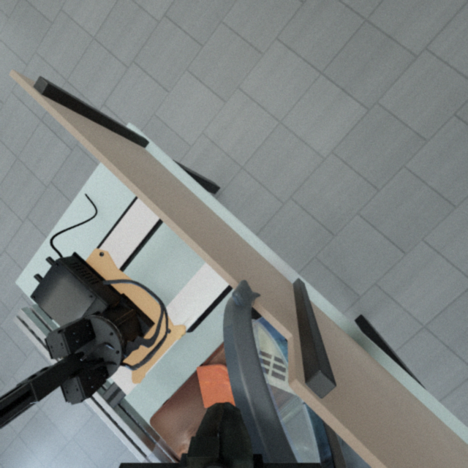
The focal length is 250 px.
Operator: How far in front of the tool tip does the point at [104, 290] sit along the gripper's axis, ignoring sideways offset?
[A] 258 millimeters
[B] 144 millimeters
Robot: A
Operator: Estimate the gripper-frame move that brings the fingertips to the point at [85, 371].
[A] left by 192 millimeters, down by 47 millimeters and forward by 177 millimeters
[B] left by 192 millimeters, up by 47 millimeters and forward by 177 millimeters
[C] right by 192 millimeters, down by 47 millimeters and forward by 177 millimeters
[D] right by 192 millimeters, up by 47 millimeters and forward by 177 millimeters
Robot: A
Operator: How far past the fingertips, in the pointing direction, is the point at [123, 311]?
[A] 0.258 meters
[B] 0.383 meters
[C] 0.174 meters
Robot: A
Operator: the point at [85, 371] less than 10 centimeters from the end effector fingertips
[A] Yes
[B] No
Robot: B
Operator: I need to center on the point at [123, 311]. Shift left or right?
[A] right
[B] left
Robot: B
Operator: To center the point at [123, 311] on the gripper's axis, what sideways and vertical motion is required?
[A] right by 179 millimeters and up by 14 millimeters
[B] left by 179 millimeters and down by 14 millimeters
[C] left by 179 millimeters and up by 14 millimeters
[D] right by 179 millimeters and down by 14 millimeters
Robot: C
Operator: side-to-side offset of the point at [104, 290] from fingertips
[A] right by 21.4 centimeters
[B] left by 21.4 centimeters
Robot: B
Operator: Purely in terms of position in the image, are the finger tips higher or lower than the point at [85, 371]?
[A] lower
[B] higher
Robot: A
